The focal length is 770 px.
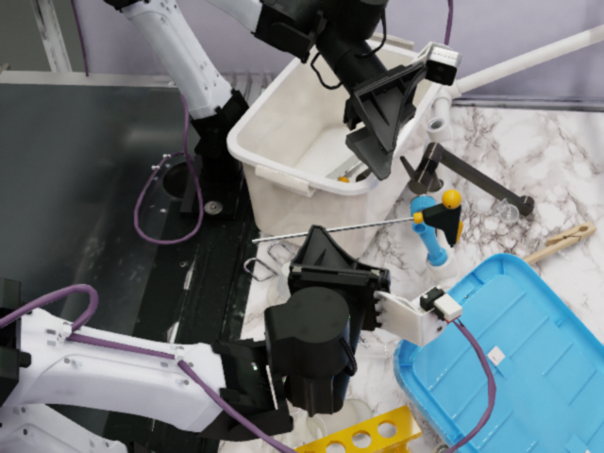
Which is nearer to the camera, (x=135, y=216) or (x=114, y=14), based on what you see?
(x=135, y=216)

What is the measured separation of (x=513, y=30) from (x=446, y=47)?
0.469 m

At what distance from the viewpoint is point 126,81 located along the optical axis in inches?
58.90

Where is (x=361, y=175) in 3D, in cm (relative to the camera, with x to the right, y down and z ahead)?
(9.6, -8.3, 123.2)

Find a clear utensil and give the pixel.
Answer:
[509, 212]

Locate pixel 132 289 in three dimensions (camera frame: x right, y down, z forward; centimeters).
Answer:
(-25.2, 9.3, 114.0)

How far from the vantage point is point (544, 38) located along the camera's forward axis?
136.9 centimetres

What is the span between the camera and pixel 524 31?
1.364m

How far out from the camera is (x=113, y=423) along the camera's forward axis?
0.989 meters

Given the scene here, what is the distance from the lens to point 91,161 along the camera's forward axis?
1.339 metres

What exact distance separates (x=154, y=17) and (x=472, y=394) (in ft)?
2.146

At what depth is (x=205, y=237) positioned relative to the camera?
3.955 feet

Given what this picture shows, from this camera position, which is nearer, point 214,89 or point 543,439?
point 543,439

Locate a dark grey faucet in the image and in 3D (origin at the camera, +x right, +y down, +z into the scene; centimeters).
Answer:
(428, 177), at (18.9, -7.3, 114.3)

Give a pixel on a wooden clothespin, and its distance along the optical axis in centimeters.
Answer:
(571,237), 115.2 centimeters

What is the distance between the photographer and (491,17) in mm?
1350

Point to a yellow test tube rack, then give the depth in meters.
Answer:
(406,425), 0.872 meters

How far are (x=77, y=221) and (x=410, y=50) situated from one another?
606mm

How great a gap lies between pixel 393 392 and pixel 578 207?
46.0 centimetres

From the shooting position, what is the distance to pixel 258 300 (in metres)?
1.118

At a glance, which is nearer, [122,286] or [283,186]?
[283,186]
